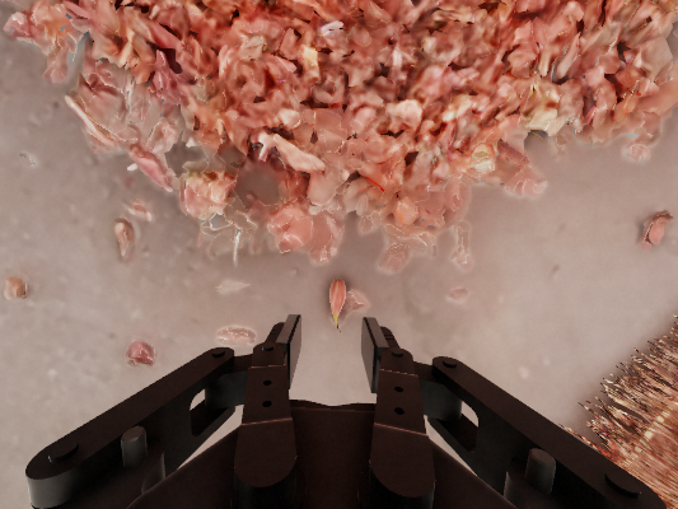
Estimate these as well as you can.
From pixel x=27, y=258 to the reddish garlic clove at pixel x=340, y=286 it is 242 millimetres.
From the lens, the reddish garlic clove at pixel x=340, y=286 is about 191 millimetres away.
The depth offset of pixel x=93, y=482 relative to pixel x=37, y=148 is -121 millimetres.
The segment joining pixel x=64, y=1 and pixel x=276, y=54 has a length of 140 millimetres.
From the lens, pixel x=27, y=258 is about 190 millimetres away.
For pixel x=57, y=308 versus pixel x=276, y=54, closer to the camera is pixel x=276, y=54.
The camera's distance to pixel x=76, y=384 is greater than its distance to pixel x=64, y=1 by 50 millimetres.
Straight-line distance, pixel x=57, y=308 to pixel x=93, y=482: 218 millimetres.
